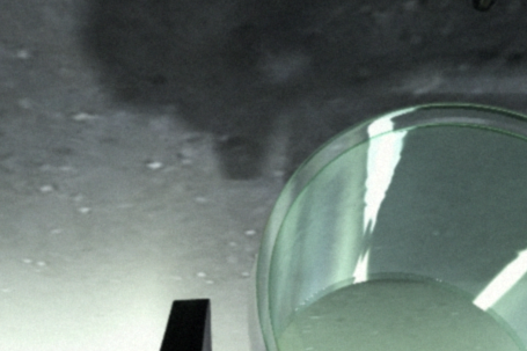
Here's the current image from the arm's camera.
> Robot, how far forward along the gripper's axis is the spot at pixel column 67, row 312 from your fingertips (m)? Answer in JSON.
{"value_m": 0.084}
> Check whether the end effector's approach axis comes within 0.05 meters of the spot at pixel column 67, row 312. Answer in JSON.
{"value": false}
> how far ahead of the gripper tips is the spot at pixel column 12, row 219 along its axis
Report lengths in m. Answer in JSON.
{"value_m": 0.038}
